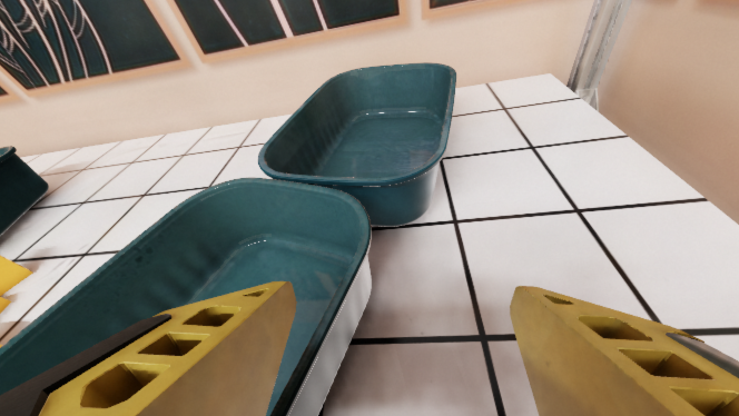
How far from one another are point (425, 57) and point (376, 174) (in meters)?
0.243

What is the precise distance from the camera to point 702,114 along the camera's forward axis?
25.7 cm

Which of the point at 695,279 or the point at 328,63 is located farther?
the point at 328,63

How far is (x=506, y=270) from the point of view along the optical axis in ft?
0.615

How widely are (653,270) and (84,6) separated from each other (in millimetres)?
722

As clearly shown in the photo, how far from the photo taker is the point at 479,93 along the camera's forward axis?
406mm

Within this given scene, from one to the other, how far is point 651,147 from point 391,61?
1.203ft

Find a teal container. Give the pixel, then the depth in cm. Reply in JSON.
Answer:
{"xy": [366, 118], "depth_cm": 39.7}

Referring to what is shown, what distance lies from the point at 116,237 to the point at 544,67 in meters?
0.630

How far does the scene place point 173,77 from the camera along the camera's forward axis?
1.518ft

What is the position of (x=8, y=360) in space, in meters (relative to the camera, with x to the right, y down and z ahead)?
(-0.186, 0.080, 0.140)

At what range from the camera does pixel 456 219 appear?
232mm

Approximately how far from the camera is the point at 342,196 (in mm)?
176

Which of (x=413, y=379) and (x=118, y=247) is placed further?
(x=118, y=247)

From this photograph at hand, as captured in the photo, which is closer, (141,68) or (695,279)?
(695,279)

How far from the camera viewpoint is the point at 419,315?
6.96 inches

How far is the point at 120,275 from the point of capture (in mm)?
177

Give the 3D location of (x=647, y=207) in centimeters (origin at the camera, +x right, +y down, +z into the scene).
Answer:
(22.4, 0.0, 20.2)
